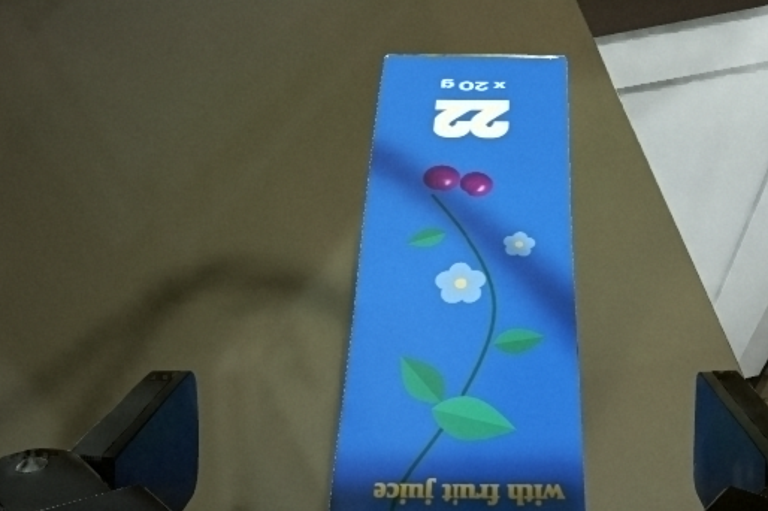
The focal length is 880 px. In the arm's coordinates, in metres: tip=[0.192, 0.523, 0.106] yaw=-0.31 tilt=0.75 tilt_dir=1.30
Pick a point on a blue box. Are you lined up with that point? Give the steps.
Blue box: at (428, 398)
Going straight down, the gripper lands at: (454, 467)
Offset right in the picture ≈ -0.006 m
Offset up in the picture ≈ 0.017 m
Picture right, in the arm's axes = (cos(yaw), sin(yaw)) = (cos(-0.31), sin(-0.31)) = (0.952, -0.305)
Picture up, in the arm's axes = (-sin(yaw), cos(yaw)) = (0.305, 0.952)
Move = offset right * picture right + offset up * picture up = -0.006 * (0.952, -0.305) + 0.017 * (0.305, 0.952) = (-0.001, 0.018) m
Goal = tip + move = (0.192, 0.523) + (-0.001, 0.018) = (0.191, 0.541) m
Length of the move = sqrt((-0.001)^2 + 0.018^2) = 0.018 m
Lined up (within 0.02 m)? 0.018 < 0.02, so yes
